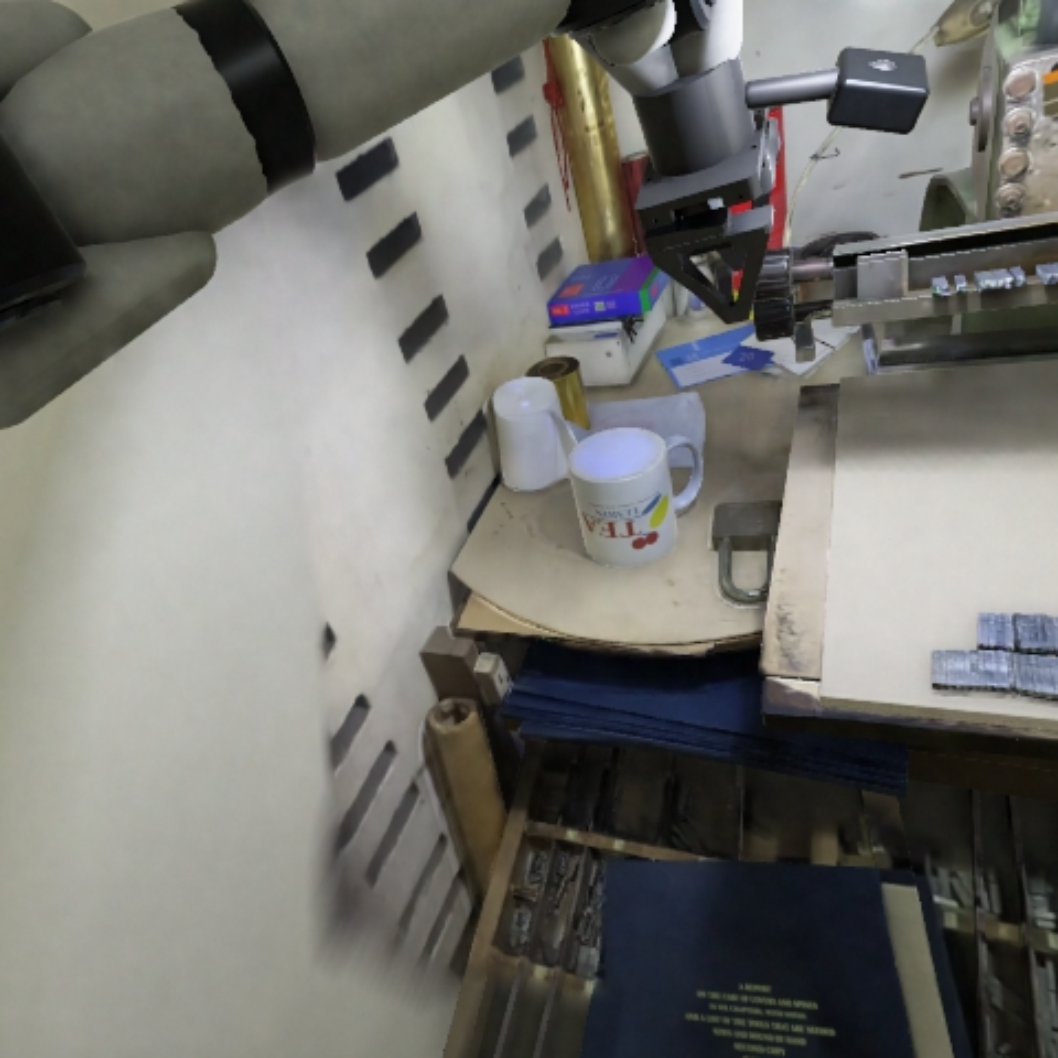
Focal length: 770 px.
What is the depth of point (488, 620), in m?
0.70
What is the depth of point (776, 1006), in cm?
59.7
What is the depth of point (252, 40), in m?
0.25
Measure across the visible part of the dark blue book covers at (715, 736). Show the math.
True size ~ 31.0 cm
Edges: (509, 699), (907, 771)
Size in pixels = sqrt((907 - 509)**2 + (771 - 699)**2) = 404 px
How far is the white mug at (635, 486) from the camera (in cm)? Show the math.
True size ~ 12.4 cm
Edges: (635, 427), (635, 566)
Size in pixels = 566 - 427 = 139 px
Depth = focal length * true size / size in pixels = 770 * 12.4 / 139 = 68.7 cm
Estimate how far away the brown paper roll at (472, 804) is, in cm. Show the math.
True size ~ 5.2 cm
Edges: (449, 810), (502, 797)
Size in pixels = sqrt((502 - 449)**2 + (810 - 797)**2) = 55 px
Depth = focal length * true size / size in pixels = 770 * 5.2 / 55 = 72.8 cm
